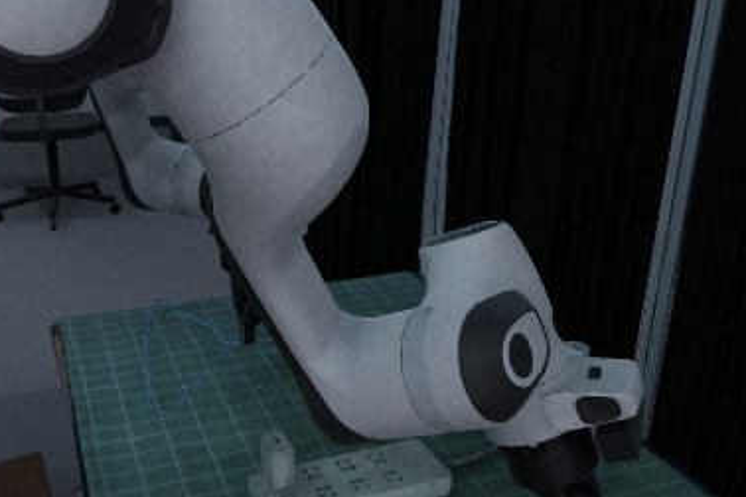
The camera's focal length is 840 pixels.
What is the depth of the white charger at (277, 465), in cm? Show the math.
Real size ≈ 6.6 cm
Opposite edges: (277, 430), (277, 489)
Size in pixels = 489 − 430 = 59 px
Distance from the camera = focal length × real size / size in pixels = 840 × 6.6 / 59 = 94.0 cm
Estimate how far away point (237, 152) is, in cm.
48.5
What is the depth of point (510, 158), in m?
1.529
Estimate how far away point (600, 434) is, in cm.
64.1
